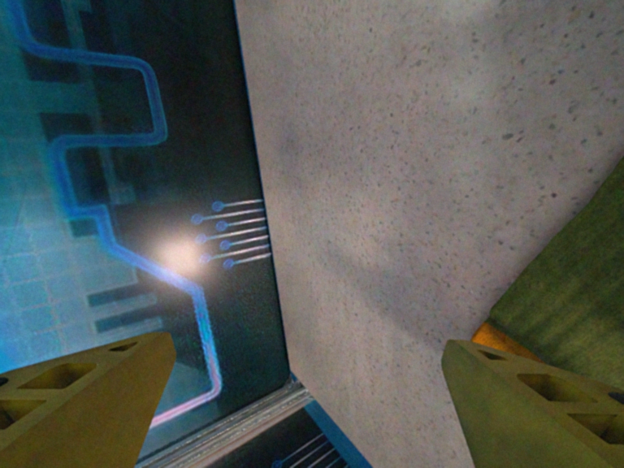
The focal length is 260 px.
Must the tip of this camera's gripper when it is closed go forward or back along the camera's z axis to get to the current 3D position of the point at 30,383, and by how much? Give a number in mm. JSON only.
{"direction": "back", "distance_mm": 32}

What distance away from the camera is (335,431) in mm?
495

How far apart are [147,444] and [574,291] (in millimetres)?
624

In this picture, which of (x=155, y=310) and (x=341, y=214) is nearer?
(x=341, y=214)

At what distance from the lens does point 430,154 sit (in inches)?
7.72

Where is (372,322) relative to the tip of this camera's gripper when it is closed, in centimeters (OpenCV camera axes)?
(6.9, 5.9, 20.1)

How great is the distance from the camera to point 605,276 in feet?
0.390

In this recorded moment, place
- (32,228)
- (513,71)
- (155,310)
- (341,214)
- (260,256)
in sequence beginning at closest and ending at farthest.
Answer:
(513,71) → (341,214) → (32,228) → (155,310) → (260,256)

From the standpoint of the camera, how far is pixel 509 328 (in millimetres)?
160

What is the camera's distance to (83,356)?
2.74 inches

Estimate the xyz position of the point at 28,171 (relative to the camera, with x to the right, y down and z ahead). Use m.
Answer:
(-0.383, -0.085, 0.353)

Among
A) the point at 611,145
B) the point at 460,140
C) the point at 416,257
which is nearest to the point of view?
the point at 611,145

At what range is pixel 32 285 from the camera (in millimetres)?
363

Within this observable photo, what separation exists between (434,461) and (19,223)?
57.4 centimetres

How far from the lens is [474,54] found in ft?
0.523

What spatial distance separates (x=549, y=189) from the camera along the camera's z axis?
0.141 m

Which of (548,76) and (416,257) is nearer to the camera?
(548,76)

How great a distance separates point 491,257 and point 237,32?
0.552 m

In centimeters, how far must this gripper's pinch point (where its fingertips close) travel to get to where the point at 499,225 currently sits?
14.9

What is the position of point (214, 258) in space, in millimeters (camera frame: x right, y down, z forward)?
(-182, 46, 484)

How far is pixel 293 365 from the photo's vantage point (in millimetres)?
539

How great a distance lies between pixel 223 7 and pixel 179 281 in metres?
0.490

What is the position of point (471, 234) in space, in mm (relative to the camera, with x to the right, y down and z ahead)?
(111, 0, 181)

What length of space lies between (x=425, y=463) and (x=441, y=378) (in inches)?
4.46

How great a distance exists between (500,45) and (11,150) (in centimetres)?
53.9

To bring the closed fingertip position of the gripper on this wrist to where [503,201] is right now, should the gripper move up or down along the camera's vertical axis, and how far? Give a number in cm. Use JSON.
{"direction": "up", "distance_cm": 6.0}

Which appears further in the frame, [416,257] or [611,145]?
[416,257]
